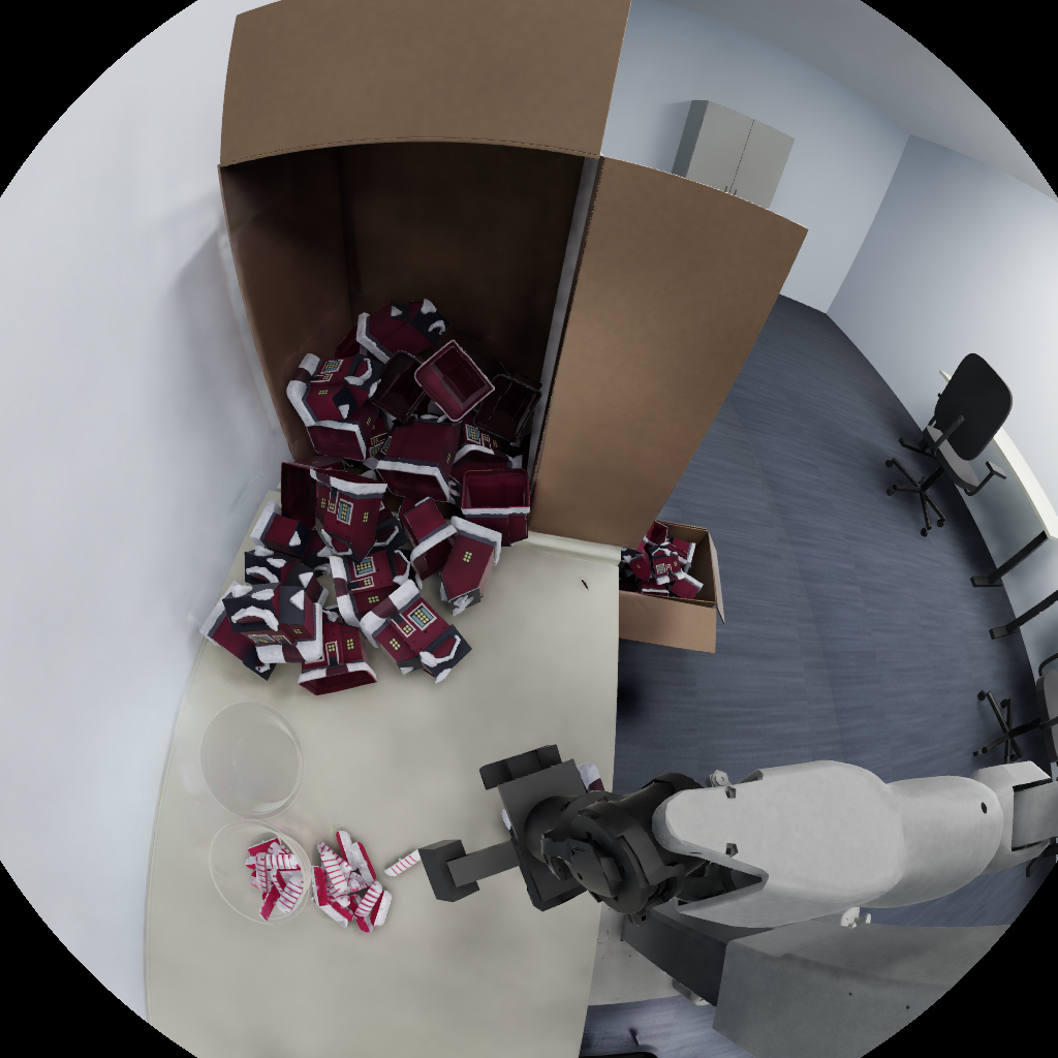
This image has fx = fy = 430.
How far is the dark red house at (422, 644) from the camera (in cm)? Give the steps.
Actual size ~ 12.1 cm
Edges: (382, 601), (448, 672)
Apparent size = sqrt((448 - 382)**2 + (672 - 601)**2) = 97 px
Depth = focal length * actual size / apparent size = 430 * 12.1 / 97 = 53.6 cm
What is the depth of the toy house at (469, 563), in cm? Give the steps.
Actual size ~ 12.1 cm
Edges: (458, 613), (478, 525)
Apparent size = sqrt((478 - 458)**2 + (613 - 525)**2) = 90 px
Depth = focal length * actual size / apparent size = 430 * 12.1 / 90 = 57.8 cm
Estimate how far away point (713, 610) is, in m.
1.217
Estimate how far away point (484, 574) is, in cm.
54.7
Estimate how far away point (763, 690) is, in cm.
130.8
